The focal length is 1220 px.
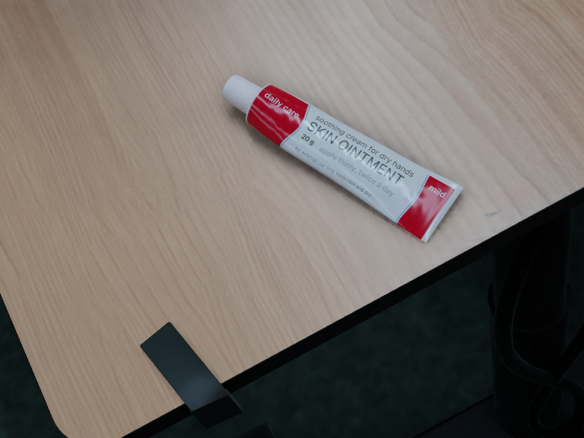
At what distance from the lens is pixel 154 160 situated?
0.64 meters

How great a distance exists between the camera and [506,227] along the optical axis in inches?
23.19

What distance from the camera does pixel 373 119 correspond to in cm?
62.7

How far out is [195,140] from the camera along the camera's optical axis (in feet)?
2.10

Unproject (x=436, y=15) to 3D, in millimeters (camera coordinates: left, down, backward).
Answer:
(-77, -108, -649)

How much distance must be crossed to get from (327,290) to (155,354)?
88 millimetres

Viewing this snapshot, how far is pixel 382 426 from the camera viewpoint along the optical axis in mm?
1181

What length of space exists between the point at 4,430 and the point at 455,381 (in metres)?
0.46

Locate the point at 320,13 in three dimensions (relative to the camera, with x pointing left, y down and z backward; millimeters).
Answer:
(-15, -112, -662)

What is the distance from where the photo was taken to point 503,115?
2.021ft

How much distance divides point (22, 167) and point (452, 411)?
64.0 cm

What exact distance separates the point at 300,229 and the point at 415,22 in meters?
0.13

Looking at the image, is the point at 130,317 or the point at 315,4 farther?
the point at 315,4

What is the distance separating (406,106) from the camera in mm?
628

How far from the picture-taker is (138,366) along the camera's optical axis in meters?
0.59

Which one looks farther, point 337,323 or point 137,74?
point 137,74

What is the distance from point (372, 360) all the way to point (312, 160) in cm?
62.7

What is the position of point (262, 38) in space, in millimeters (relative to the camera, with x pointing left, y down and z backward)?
(16, -98, -661)

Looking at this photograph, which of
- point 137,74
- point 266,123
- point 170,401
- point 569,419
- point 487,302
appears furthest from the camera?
point 487,302

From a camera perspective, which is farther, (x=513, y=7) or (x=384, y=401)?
(x=384, y=401)

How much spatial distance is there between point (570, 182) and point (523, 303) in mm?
253

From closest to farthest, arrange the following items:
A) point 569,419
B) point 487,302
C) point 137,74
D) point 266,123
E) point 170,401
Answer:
point 170,401 → point 266,123 → point 137,74 → point 569,419 → point 487,302

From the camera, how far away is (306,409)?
1.20m
